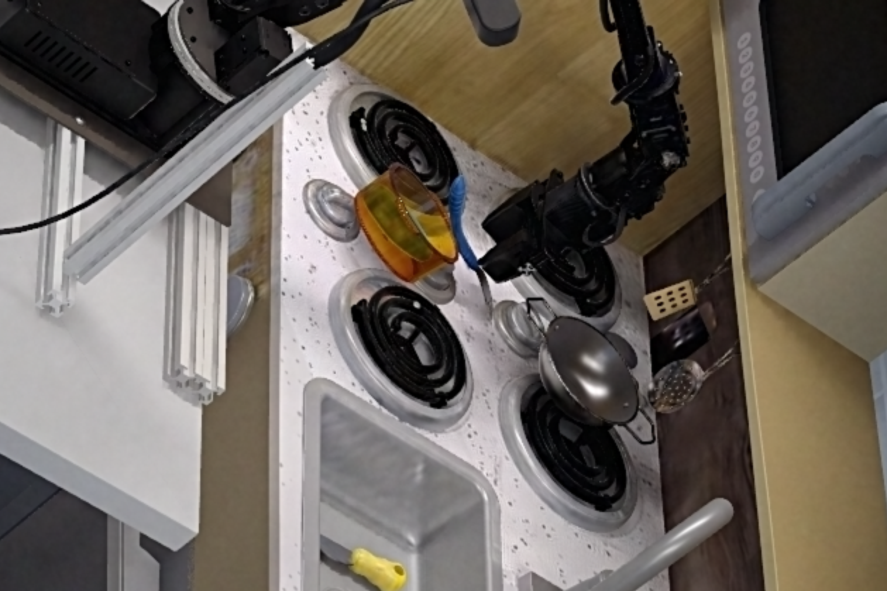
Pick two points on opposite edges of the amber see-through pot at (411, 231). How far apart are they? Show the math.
True size ≈ 8.1 cm
Edges: (376, 179), (437, 270)
Apparent size = √((437 − 376)² + (270 − 179)²) = 110 px
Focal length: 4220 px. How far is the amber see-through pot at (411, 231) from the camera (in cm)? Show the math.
Distance from the camera = focal length × true size ÷ apparent size = 4220 × 8.1 ÷ 110 = 310.7 cm
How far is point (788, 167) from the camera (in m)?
3.05
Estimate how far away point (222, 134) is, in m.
2.74
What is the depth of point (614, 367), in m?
3.21
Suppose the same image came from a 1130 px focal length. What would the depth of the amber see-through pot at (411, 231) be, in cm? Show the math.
Distance from the camera = focal length × true size ÷ apparent size = 1130 × 8.1 ÷ 110 = 83.2 cm
